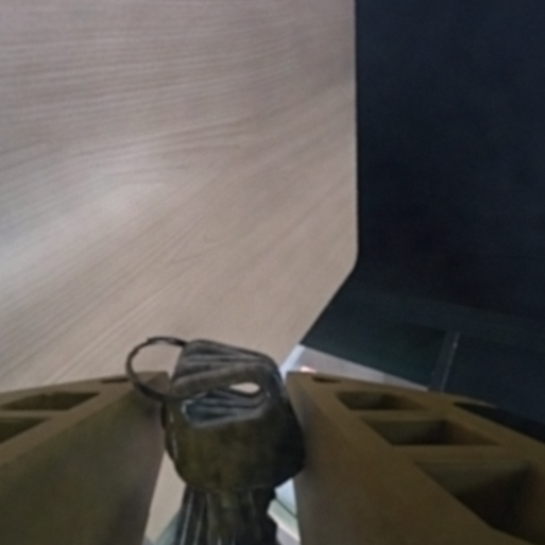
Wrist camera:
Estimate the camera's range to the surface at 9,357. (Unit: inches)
Estimated at 5.5 in.

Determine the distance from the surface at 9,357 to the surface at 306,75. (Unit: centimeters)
Approximately 35.3 cm.

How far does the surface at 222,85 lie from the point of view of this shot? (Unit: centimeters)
About 24.3 cm.

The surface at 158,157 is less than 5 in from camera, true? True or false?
False

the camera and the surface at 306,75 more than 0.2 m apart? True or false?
True

